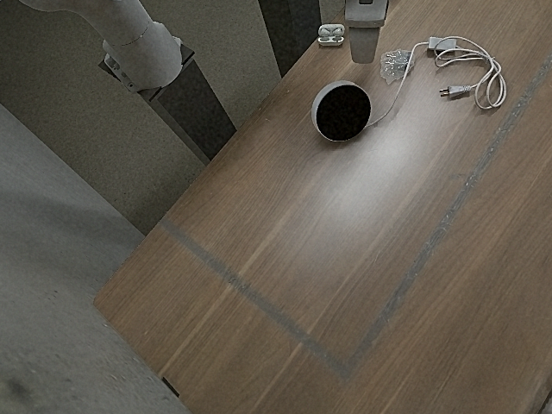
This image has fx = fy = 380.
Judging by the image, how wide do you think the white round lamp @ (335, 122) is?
~118 millimeters
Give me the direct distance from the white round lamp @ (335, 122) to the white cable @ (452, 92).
~258 millimeters
